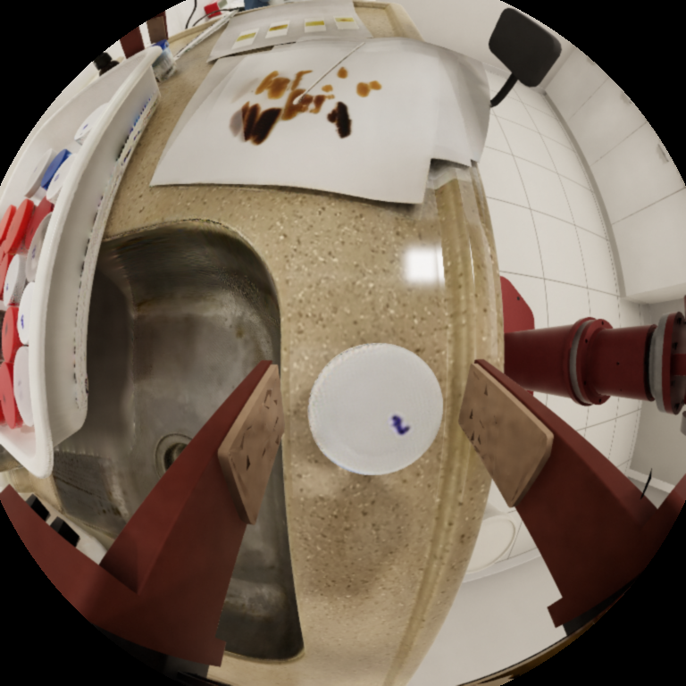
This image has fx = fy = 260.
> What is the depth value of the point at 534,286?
99.4 cm
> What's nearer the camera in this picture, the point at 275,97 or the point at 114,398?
the point at 275,97
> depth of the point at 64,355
10.0 cm
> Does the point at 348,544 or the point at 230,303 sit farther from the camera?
the point at 230,303
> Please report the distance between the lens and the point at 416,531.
12.6 cm
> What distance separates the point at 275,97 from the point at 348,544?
32.0 cm
